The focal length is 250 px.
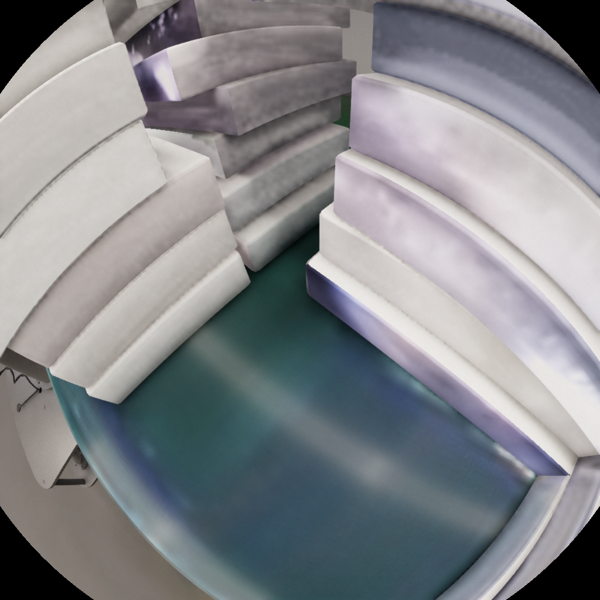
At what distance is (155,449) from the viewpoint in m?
0.10

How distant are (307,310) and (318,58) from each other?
0.14m

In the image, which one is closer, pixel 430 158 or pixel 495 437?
pixel 430 158

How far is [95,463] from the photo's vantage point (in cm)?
8.7

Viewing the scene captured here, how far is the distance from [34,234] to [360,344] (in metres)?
0.14

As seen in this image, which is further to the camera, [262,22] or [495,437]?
[495,437]

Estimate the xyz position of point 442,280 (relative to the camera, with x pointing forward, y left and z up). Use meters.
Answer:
(0.068, -0.044, 0.006)

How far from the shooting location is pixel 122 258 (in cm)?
7.2

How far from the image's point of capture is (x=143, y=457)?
0.301ft

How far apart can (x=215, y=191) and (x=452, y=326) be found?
0.10 meters

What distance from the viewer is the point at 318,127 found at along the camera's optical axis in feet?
0.45

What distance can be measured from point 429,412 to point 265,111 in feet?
0.52

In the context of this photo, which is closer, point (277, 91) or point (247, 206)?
point (277, 91)

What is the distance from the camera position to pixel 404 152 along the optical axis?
5.6 cm

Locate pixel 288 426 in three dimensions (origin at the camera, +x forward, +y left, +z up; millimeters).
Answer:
(100, 5, -56)

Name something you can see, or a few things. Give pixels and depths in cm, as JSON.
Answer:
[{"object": "pack", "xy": [164, 75], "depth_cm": 5.8}]

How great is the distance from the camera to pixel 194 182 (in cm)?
7.8

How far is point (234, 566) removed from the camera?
65mm
